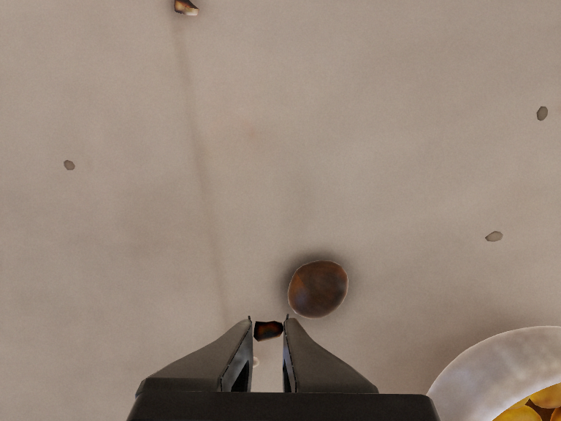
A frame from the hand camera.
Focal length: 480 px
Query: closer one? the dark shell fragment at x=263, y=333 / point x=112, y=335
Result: The dark shell fragment at x=263, y=333
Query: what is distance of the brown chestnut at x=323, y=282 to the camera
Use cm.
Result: 20.7 cm
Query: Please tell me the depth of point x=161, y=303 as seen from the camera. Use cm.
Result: 22.2 cm
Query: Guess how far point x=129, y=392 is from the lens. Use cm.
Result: 23.4 cm
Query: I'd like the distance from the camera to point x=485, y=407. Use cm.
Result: 17.6 cm
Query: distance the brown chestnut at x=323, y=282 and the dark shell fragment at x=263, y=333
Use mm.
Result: 38 mm
